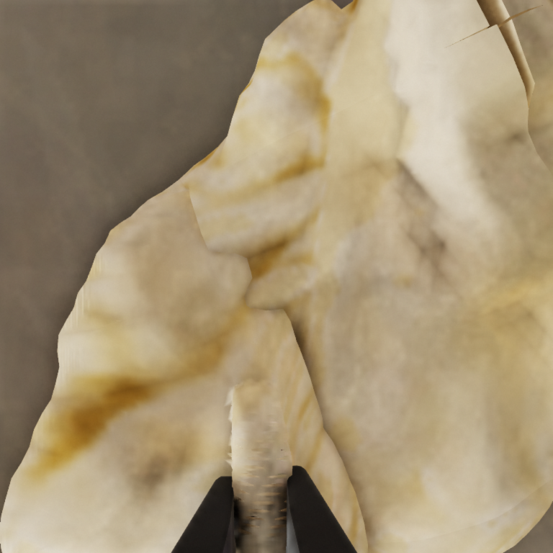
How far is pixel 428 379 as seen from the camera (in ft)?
0.459

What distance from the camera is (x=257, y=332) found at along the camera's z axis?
0.129m

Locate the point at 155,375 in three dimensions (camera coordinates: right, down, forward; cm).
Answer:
(-2.4, 2.0, 12.8)

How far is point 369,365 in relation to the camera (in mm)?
142

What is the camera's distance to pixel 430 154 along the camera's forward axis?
0.126 meters

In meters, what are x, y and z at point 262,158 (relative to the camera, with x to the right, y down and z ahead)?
(-0.003, -0.026, 0.139)

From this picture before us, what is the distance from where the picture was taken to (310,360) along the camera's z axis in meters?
0.141

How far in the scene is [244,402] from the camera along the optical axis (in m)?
0.110

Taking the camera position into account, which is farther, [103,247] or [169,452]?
[103,247]

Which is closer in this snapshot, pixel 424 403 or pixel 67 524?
pixel 67 524

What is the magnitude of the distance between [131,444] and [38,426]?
3.0cm

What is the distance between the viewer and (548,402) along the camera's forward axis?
14.3 cm

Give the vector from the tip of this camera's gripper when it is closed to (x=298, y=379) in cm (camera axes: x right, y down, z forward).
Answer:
(0.8, -1.8, 2.2)

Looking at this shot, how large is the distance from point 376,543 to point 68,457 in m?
0.076

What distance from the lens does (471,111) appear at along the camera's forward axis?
0.390 ft

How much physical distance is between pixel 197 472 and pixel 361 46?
0.093 m

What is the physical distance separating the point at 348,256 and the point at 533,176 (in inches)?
1.54

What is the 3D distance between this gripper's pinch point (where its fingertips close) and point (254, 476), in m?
0.015

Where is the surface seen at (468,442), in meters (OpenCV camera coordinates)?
(0.042, 0.036, 0.140)

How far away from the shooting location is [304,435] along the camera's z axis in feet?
0.443

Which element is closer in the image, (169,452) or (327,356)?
(169,452)

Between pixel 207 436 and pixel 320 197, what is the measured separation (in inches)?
2.18

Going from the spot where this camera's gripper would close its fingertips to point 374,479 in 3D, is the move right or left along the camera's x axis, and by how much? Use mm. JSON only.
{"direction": "right", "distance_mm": 25}

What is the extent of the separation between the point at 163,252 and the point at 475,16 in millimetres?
77
